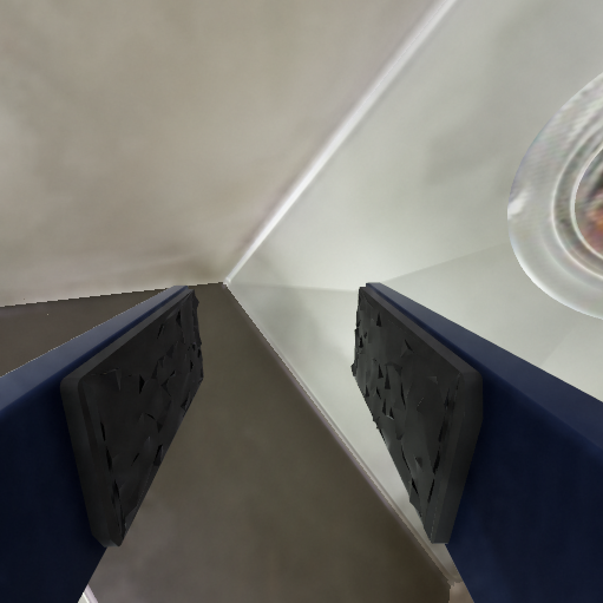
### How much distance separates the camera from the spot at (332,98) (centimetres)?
It's 22.1 centimetres away.

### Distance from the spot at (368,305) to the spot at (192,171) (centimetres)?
My estimate is 16.0 centimetres.

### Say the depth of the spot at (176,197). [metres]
Looks like 0.197 metres.

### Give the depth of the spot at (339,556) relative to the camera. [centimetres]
20.6 centimetres, roughly.

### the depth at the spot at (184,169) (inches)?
7.3 inches or so.

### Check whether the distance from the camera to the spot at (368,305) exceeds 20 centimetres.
no

